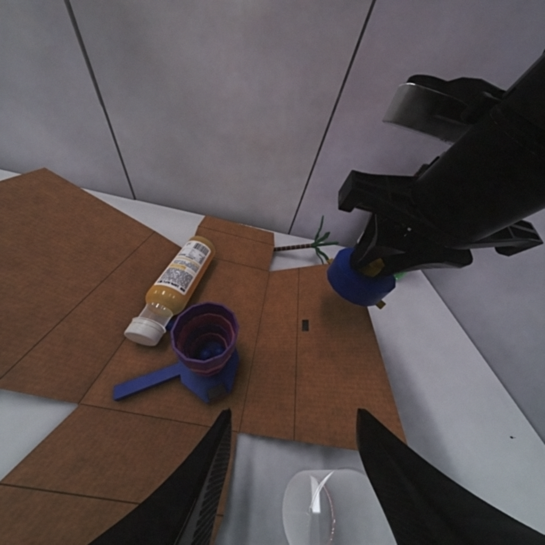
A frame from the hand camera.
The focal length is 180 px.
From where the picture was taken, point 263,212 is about 0.454 m away.
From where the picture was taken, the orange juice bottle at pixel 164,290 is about 0.243 m away.
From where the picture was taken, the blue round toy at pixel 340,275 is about 0.196 m away.
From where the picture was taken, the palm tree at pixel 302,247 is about 0.409 m away.
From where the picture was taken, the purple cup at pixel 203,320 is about 0.213 m away.
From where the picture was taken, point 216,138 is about 0.348 m away.
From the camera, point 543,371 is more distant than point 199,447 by 0.209 m.
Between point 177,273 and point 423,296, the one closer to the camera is point 177,273.
